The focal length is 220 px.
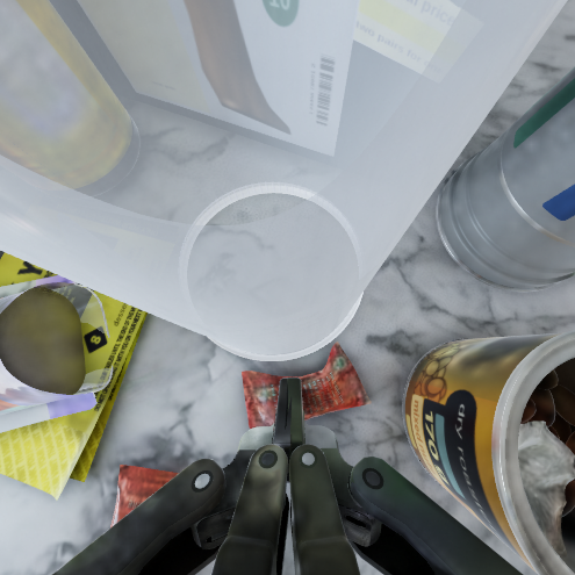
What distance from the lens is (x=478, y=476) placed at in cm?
6.2

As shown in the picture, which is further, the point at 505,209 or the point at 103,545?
the point at 505,209

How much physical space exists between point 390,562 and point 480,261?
14.4 cm

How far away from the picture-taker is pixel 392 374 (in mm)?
118

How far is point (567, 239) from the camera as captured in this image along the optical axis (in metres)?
0.096

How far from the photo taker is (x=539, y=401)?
0.093m

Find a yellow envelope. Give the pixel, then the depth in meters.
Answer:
(88, 458), 0.111 meters

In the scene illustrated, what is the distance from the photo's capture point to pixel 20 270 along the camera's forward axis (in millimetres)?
145

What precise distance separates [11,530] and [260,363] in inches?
5.98

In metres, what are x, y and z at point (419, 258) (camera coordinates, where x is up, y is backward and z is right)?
(0.016, -0.139, 0.086)

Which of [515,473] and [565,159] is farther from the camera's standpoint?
[565,159]

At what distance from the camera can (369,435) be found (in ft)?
0.357

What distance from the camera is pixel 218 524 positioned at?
0.055m

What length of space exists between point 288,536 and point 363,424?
0.066 m

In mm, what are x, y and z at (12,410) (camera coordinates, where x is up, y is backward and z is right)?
(-63, -107, -135)

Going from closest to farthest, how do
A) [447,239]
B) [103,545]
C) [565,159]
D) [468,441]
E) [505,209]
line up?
[103,545] < [468,441] < [565,159] < [505,209] < [447,239]

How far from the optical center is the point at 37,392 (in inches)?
3.67

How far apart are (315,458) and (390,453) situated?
0.075m
